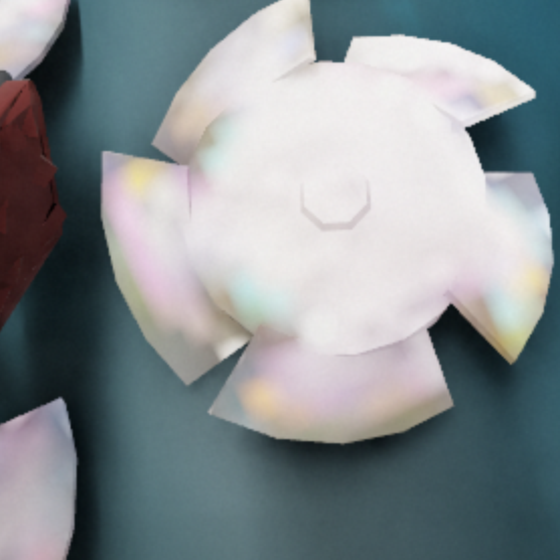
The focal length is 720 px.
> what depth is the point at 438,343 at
3 inches
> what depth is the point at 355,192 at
3 inches
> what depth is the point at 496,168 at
3 inches
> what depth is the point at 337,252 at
3 inches
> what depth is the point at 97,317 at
3 inches
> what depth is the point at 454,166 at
3 inches
